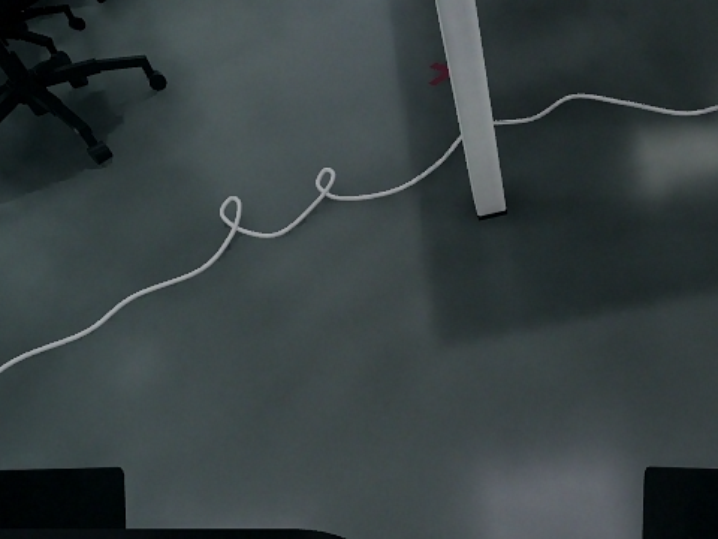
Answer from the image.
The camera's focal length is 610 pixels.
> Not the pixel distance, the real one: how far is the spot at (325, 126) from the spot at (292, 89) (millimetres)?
The real-world distance between the spot at (325, 126) and the spot at (292, 89) is approximately 255 mm.
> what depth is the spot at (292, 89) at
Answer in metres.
The distance from the camera to the spot at (292, 89) is 1.627 m.
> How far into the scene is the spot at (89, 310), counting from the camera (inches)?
From the viewpoint of this photo, the spot at (89, 310) is 46.7 in away.
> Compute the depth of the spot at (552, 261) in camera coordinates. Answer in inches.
The depth of the spot at (552, 261) is 37.0 in.
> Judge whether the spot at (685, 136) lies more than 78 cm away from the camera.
yes
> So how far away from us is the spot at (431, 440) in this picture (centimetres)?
The z-distance from the camera to the spot at (431, 440) is 78.4 cm.
